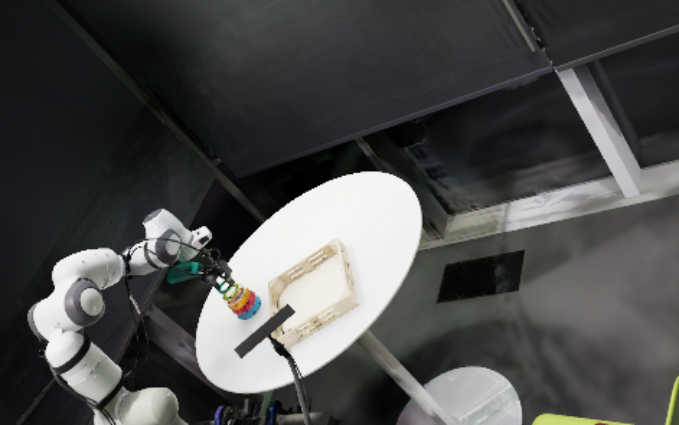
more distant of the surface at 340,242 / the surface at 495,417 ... The surface at 495,417.
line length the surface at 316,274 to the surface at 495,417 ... 3 feet.
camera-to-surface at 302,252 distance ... 8 feet.
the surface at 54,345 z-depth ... 6 feet.
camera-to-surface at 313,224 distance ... 9 feet.
